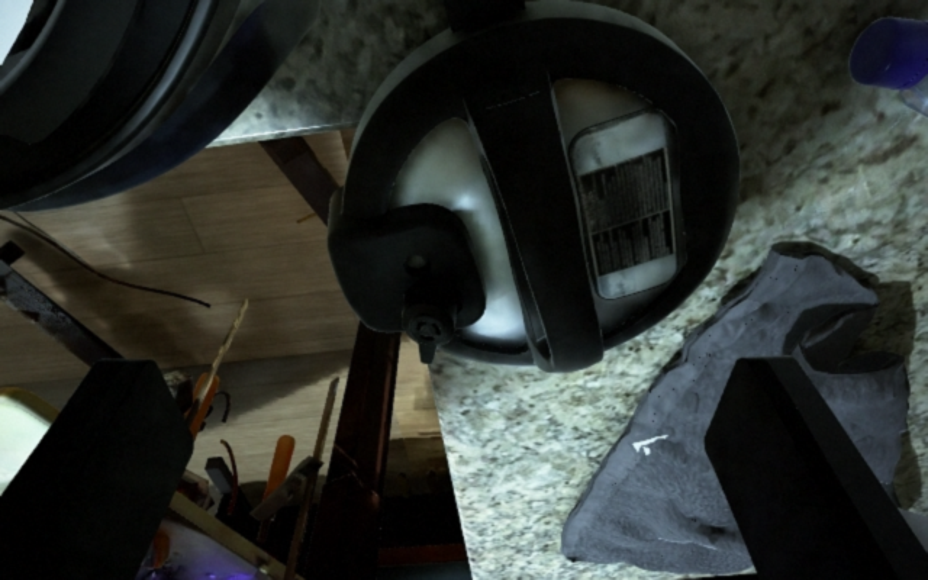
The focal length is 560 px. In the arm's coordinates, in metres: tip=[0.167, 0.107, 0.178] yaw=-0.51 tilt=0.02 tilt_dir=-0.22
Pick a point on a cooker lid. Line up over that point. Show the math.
Cooker lid: pixel (606, 161)
Spot straight below the gripper: (447, 57)
Gap right in the picture ≈ 0.079 m
Gap up in the picture ≈ -0.046 m
Picture right, in the arm's axes = (cos(yaw), sin(yaw)) = (cos(-0.51), sin(-0.51)) = (0.873, -0.488)
Picture up, in the arm's axes = (-sin(yaw), cos(yaw)) = (0.488, 0.873)
Move = gap right × picture right + gap up × picture up = 0.079 × (0.873, -0.488) + (-0.046) × (0.488, 0.873) = (0.047, -0.079) m
New position = tip + move = (0.167, 0.107) + (0.047, -0.079) = (0.214, 0.028) m
Length of the move = √(0.047² + (-0.079)²) = 0.092 m
Lined up already (within 0.02 m)? 0.092 ≥ 0.02, so no
